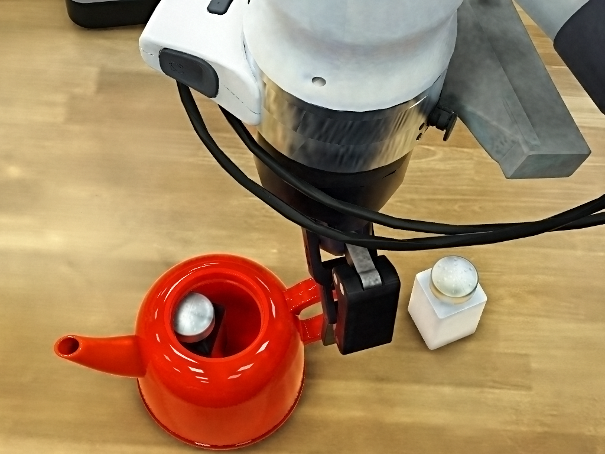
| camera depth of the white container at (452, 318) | 72.8 cm |
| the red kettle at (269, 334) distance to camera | 67.5 cm |
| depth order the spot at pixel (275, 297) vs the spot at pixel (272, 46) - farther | the spot at pixel (275, 297) |
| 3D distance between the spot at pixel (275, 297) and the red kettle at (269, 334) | 2.5 cm |
